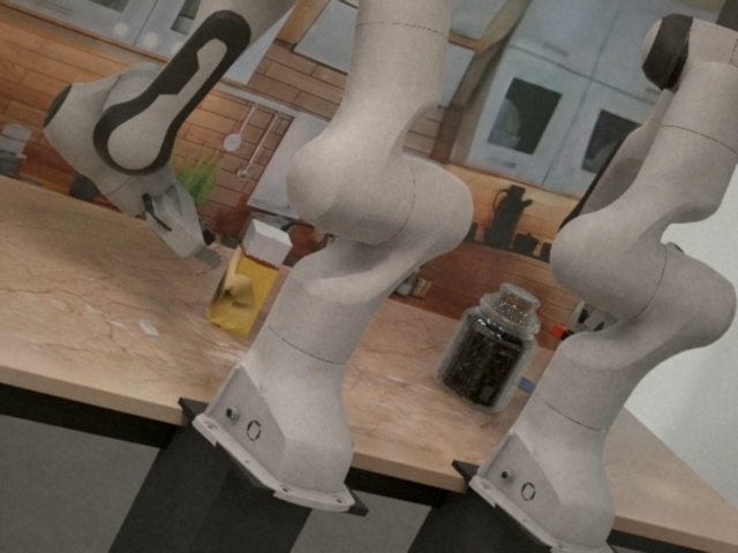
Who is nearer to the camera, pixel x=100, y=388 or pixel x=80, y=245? pixel x=100, y=388
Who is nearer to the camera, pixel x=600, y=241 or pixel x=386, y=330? pixel x=600, y=241
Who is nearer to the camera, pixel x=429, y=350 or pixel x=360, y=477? pixel x=360, y=477
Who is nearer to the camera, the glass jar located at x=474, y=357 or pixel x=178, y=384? pixel x=178, y=384
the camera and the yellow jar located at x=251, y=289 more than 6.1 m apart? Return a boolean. False
